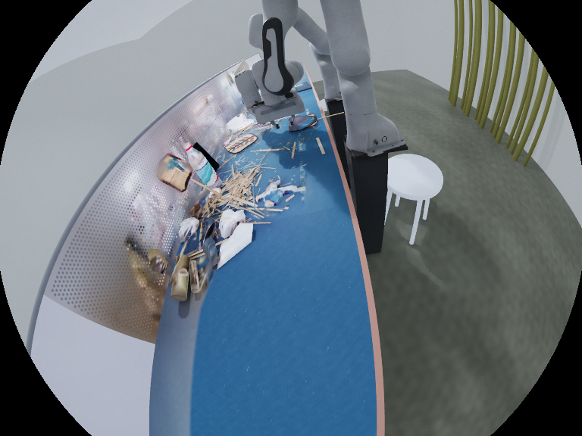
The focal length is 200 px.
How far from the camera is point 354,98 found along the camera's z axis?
522mm

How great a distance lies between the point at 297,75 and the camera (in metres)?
0.545

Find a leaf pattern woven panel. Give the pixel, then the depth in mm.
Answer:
(239, 144), 992 mm

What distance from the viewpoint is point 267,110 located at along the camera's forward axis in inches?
28.13

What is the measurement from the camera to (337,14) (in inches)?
12.71

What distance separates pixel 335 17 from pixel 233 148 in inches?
30.68

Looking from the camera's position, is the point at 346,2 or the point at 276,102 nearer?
the point at 346,2

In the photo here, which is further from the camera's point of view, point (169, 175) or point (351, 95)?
point (169, 175)

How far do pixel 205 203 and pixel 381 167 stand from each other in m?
0.691

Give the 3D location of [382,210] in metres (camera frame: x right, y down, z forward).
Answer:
(0.425, -0.034, 0.884)

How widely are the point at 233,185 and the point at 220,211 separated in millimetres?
128

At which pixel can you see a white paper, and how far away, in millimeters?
(226, 250), 550 millimeters

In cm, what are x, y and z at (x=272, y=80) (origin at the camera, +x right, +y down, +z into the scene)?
(-5.5, -40.8, 50.8)

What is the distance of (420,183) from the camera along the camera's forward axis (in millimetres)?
858

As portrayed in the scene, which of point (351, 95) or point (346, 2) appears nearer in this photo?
point (346, 2)

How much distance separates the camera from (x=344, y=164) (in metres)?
1.412

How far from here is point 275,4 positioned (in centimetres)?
34.5

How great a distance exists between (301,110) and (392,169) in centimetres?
58.3

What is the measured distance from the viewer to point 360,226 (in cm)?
97.8
